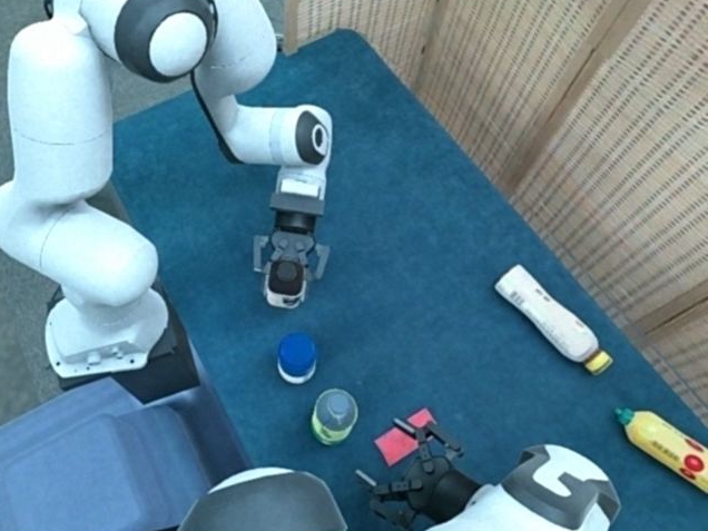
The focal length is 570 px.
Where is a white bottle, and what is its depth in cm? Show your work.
Position in the image: (557, 325)
Edges: (538, 328), (560, 305)
Size in pixels = √((560 - 538)² + (328 - 305)²) = 32 px
True size ≈ 5.7 cm
Distance from the camera = focal length · true size / size in pixels = 570 · 5.7 / 32 = 101.5 cm
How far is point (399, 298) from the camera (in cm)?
110.0
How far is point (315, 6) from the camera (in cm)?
133.2
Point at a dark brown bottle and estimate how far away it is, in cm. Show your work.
Position in the image: (288, 293)
Edges: (267, 281), (302, 286)
Size in pixels = √((302 - 267)² + (286 - 281)²) = 35 px
True size ≈ 5.7 cm
Distance from the camera = focal length · true size / size in pixels = 570 · 5.7 / 35 = 92.8 cm
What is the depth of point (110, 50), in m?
0.588
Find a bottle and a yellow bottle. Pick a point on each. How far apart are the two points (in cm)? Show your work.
Bottle: at (330, 430), depth ≈ 84.5 cm
Yellow bottle: at (669, 443), depth ≈ 91.6 cm
Gap in the image plane ≈ 55.8 cm
Depth gap = 91.6 - 84.5 = 7.1 cm
Straight-line distance = √(gap in the image plane² + depth gap²) = √(55.8² + 7.1²) = 56.2 cm
